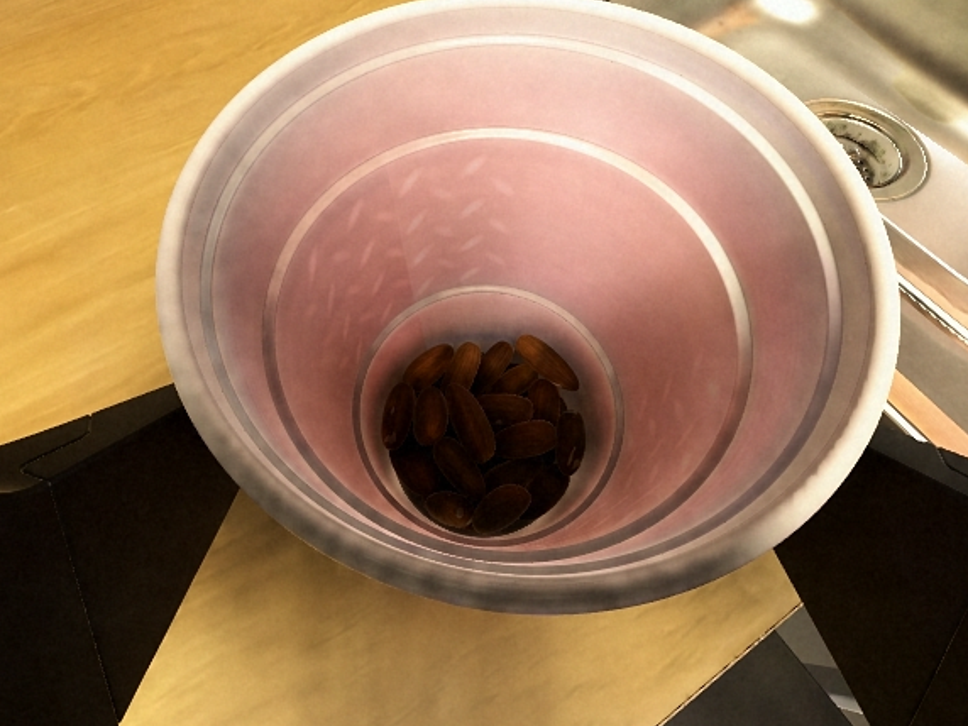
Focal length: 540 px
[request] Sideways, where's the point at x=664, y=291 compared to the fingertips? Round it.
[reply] 4 cm to the right.
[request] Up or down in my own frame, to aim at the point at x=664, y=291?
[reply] Up.
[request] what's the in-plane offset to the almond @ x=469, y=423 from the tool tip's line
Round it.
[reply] 0 cm to the left, 3 cm down.
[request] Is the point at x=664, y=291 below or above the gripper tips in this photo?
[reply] Above.
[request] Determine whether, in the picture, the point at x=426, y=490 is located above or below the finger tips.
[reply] Below.
